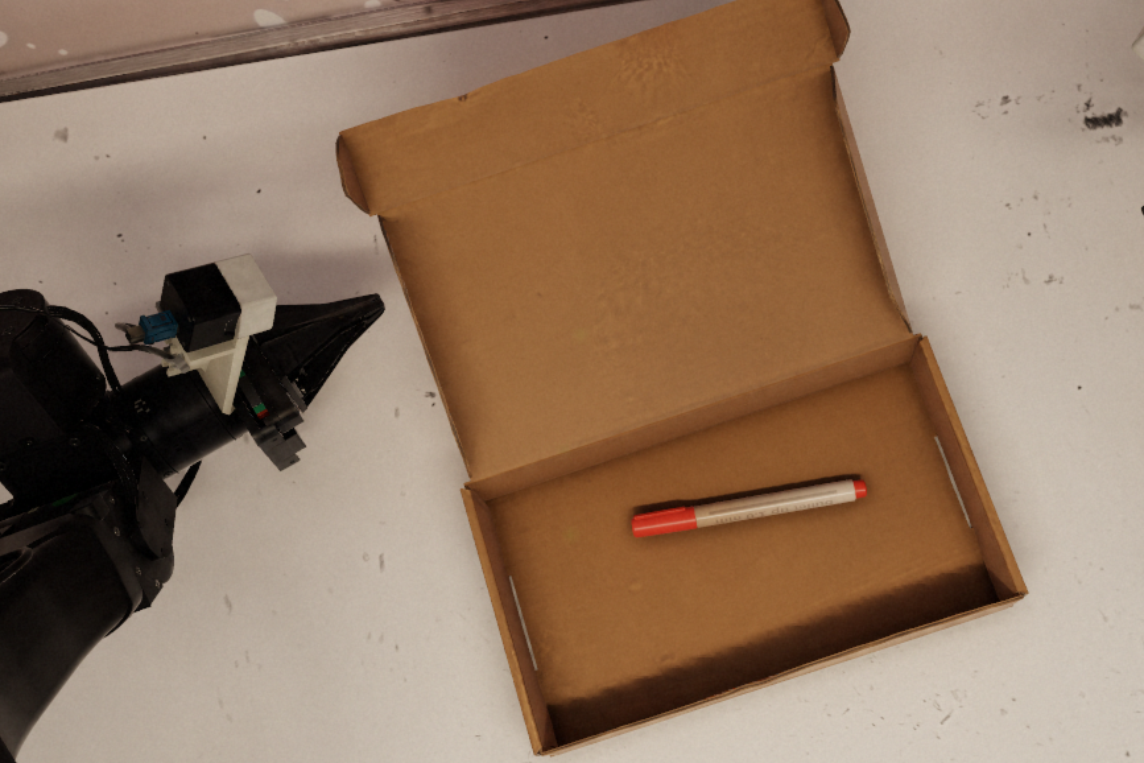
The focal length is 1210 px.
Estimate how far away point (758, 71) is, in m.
0.671
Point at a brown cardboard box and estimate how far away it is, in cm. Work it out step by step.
Location: (577, 334)
Endpoints: (578, 52), (786, 680)
Span in pixels = sqrt((786 - 578)**2 + (680 - 52)**2) = 662 px
Actual span ~ 37.4 cm
Distance = focal length * actual span / span in pixels = 1210 * 37.4 / 662 = 68.4 cm
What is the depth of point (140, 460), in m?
0.635
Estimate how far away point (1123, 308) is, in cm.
73.6
